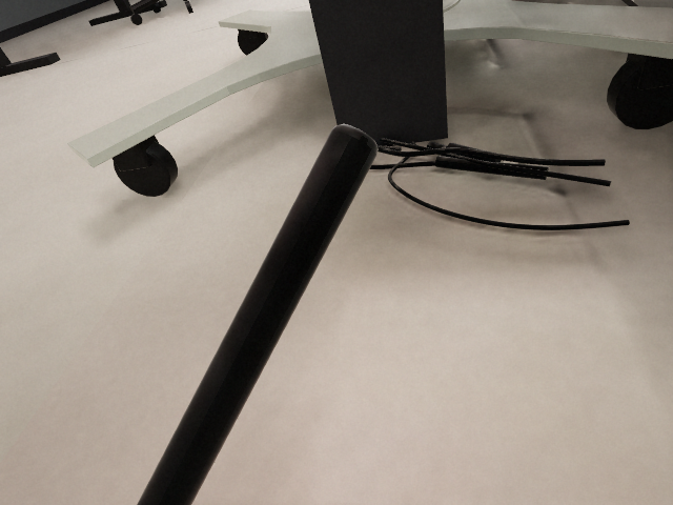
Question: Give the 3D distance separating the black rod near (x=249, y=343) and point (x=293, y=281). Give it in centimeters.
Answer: I get 2.0 cm.

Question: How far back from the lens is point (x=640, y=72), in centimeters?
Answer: 39.7 cm from the camera.

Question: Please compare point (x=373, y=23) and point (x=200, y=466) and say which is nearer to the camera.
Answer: point (x=200, y=466)

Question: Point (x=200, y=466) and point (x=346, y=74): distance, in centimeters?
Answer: My estimate is 46.3 cm.

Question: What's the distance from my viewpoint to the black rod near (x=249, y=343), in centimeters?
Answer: The depth is 10.1 cm.

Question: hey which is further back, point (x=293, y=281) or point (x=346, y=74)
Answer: It would be point (x=346, y=74).

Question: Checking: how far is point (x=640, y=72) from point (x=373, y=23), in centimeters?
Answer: Somewhere around 27.7 cm.

